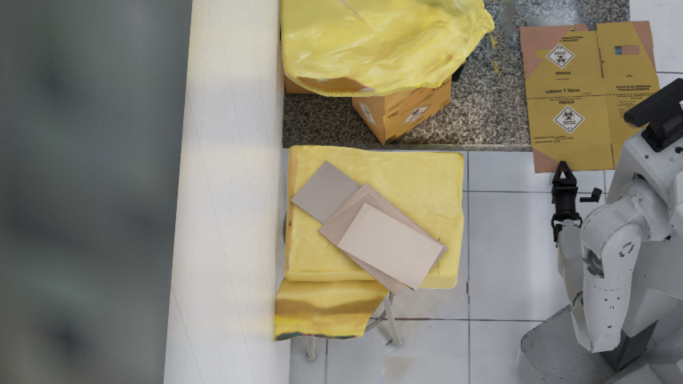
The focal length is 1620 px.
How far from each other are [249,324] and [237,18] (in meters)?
0.759

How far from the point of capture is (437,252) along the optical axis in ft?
14.476

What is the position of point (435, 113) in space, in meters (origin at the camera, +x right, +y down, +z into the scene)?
(0.270, -0.226, 4.664)

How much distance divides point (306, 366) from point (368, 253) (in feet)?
2.762

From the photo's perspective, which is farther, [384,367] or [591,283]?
[384,367]

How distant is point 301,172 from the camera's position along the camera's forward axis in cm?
450.1

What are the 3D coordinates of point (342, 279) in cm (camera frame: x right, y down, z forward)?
(0.4, 24.0, 444.4)

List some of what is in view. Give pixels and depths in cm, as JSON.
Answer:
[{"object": "cardboard box", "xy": [439, 96], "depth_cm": 458.4}, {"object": "beige cardboard sheet", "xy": [403, 244], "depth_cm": 441.6}, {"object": "stool", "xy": [387, 310], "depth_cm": 491.8}, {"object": "grey cardboard sheet", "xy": [325, 189], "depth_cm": 447.5}, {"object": "brown cardboard sheet", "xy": [349, 210], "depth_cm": 445.0}]

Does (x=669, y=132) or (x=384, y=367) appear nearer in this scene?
(x=669, y=132)

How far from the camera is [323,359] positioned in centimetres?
512.9

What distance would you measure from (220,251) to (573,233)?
1637 millimetres

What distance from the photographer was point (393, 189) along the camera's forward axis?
14.789 feet

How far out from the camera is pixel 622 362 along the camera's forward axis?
15.716ft

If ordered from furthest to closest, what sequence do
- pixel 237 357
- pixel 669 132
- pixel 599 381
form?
pixel 599 381, pixel 669 132, pixel 237 357

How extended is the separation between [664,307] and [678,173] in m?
0.871

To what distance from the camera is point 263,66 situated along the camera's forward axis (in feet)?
13.039

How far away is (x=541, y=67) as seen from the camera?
4.730 m

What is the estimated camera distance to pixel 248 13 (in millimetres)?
3554
